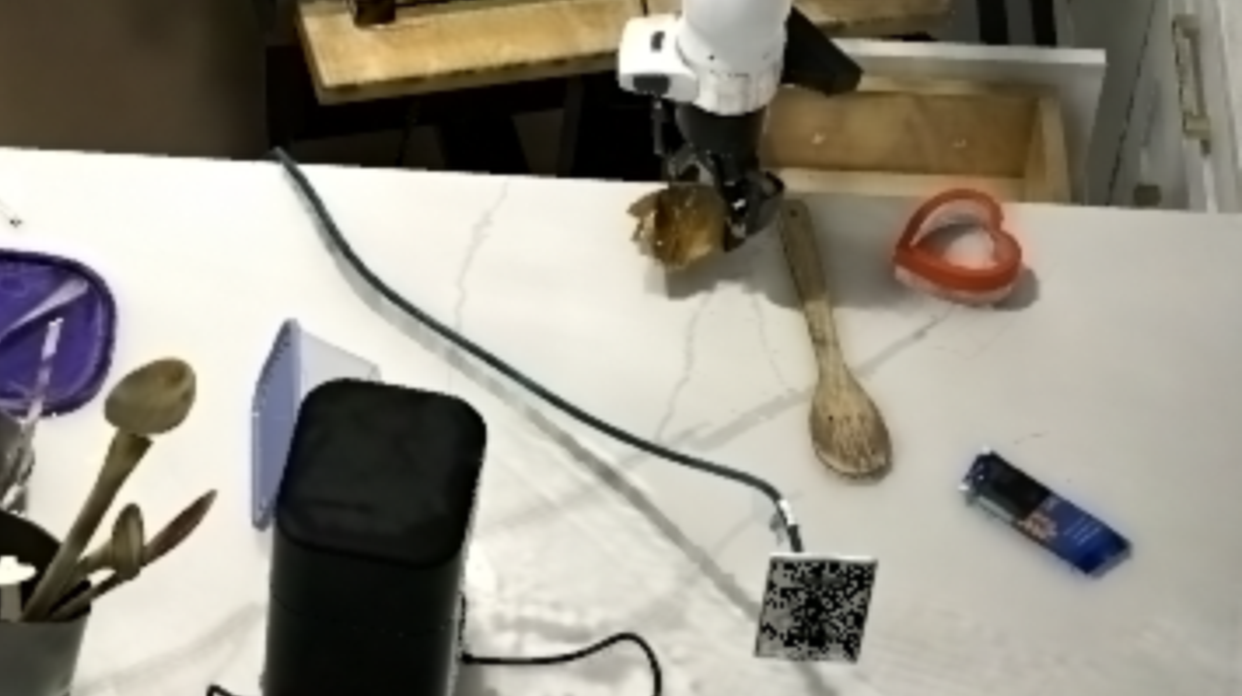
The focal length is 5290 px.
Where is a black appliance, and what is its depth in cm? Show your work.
Location: (341, 599)
Edge pixels: (270, 562), (464, 584)
Apparent span = sqrt((464 - 270)^2 + (584 - 562)^2) = 195 px
Real span: about 14.4 cm
Depth = focal length * real span / apparent span = 5290 * 14.4 / 195 = 390.6 cm
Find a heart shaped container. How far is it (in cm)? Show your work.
Location: (967, 281)
Edge pixels: (909, 221), (1017, 275)
Apparent span = sqrt((1017 - 909)^2 + (275 - 221)^2) = 121 px
Real span: about 10.0 cm
Depth = focal length * real span / apparent span = 5290 * 10.0 / 121 = 437.2 cm
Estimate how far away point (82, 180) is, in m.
4.444
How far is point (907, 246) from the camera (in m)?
4.385
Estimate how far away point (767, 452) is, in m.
4.273
